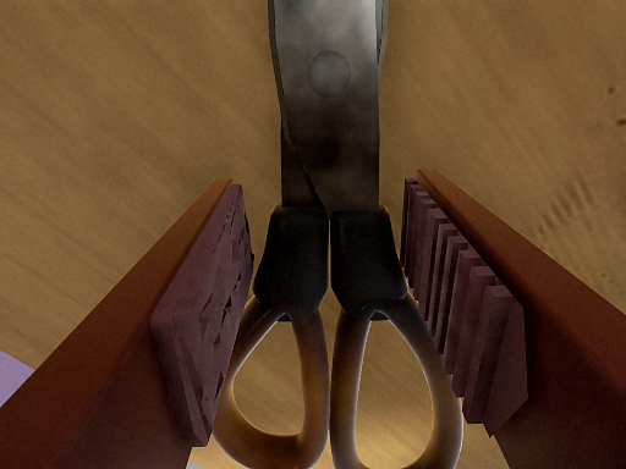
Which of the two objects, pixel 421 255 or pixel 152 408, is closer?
pixel 152 408

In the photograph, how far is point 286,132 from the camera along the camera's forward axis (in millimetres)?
64

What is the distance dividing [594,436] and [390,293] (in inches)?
1.85

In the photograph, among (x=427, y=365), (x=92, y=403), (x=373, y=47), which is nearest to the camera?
(x=92, y=403)

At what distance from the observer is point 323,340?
0.275ft

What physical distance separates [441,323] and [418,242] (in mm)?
16

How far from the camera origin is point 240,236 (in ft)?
0.231

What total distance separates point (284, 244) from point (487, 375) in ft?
0.134

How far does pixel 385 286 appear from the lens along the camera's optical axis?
7.4cm

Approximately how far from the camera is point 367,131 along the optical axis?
6.3cm

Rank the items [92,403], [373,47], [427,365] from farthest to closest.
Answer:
1. [427,365]
2. [373,47]
3. [92,403]

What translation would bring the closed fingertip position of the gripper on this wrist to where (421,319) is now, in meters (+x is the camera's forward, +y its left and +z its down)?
(0.000, -0.021, 0.021)

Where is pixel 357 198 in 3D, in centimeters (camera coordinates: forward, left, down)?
(6.9, -0.8, -0.7)

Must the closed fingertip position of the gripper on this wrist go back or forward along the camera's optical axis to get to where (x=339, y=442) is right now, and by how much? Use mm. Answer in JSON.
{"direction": "forward", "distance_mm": 17}

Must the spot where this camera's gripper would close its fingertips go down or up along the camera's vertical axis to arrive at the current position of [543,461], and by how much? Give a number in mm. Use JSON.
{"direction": "down", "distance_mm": 24}

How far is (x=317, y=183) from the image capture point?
68 mm

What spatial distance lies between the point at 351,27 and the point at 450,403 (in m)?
0.085

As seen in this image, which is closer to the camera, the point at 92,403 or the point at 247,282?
the point at 92,403

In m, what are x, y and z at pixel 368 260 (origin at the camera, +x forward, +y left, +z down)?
(0.072, -0.011, 0.005)

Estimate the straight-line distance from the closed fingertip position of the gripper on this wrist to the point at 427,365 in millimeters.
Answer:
40

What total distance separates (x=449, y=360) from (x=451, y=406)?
0.046 meters

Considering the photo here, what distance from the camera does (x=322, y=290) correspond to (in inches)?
3.00

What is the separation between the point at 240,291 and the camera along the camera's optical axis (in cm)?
6.8

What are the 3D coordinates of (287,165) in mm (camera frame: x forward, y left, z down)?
(68, 5, -13)

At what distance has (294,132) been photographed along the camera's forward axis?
6.4cm
